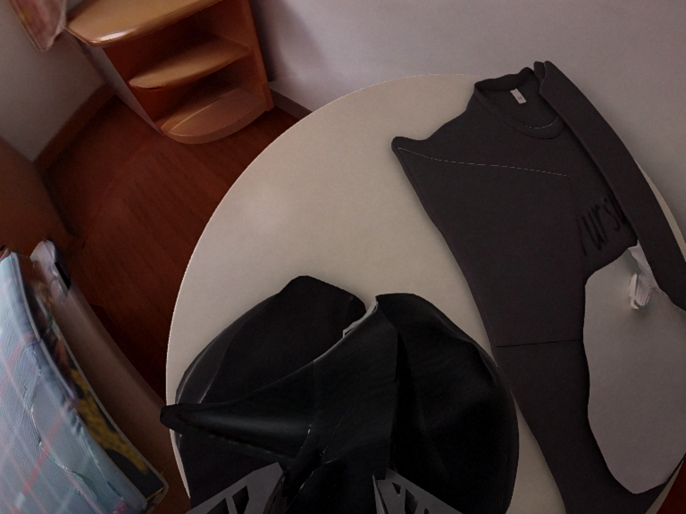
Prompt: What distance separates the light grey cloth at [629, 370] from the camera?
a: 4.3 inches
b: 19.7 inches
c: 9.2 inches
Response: c: 9.2 inches

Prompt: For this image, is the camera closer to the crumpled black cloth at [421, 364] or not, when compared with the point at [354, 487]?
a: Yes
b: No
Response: b: No

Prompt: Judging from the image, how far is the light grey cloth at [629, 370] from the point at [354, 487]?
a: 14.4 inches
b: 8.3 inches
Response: a: 14.4 inches

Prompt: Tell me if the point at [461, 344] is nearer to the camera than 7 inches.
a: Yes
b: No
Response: a: Yes

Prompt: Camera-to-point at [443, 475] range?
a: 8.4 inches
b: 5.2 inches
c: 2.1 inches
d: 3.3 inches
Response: d: 3.3 inches

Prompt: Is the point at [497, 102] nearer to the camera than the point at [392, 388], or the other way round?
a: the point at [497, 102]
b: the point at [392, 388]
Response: b: the point at [392, 388]

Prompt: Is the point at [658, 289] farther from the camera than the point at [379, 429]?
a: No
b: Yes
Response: b: Yes

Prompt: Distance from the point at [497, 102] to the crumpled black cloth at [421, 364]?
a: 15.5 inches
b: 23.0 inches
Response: a: 15.5 inches

